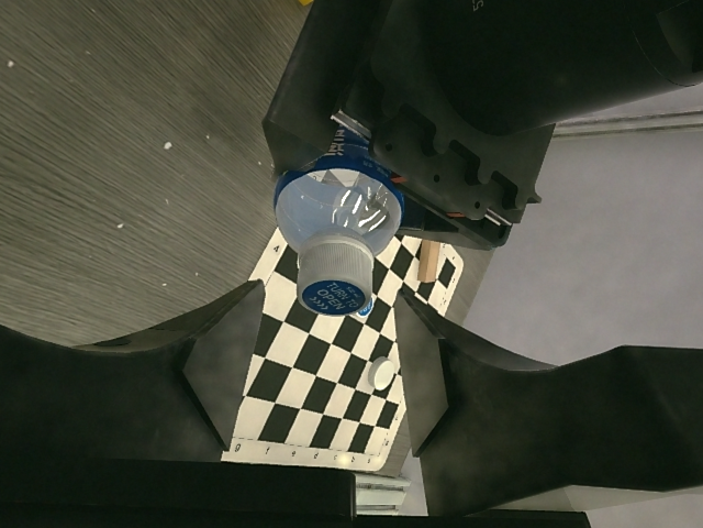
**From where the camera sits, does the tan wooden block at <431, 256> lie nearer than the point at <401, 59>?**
no

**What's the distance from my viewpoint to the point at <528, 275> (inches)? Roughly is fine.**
25 in

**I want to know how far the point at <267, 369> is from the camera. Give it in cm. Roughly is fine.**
32 cm

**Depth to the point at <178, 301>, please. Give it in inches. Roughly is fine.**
10 in

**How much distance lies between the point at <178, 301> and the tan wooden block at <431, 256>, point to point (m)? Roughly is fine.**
0.31 m

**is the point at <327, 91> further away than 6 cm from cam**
yes

